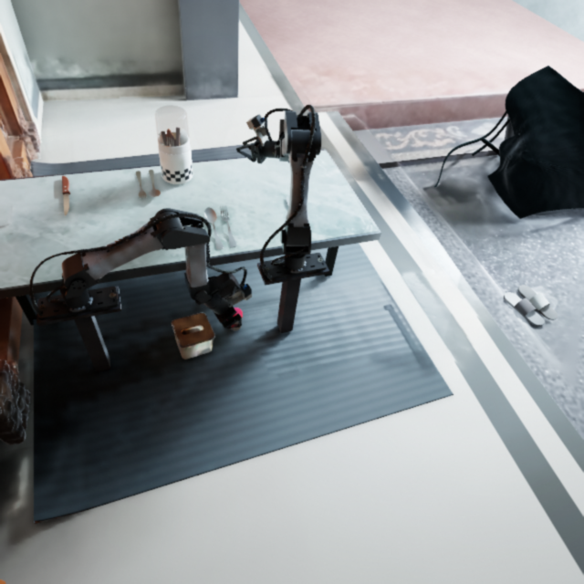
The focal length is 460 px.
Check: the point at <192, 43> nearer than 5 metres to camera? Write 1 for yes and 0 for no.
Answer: 1
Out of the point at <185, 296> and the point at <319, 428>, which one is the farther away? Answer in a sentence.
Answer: Of the point at <185, 296> and the point at <319, 428>, the more remote from the camera is the point at <185, 296>.
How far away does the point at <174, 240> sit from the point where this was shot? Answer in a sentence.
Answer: The point at <174, 240> is at a depth of 1.16 metres.
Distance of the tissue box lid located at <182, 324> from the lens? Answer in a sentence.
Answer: The tissue box lid located at <182, 324> sits 1.52 metres from the camera.
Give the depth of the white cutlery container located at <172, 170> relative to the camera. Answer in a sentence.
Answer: The camera depth at the white cutlery container located at <172, 170> is 1.59 metres.
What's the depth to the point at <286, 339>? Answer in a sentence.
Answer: The z-distance from the camera to the point at <286, 339> is 1.63 metres.
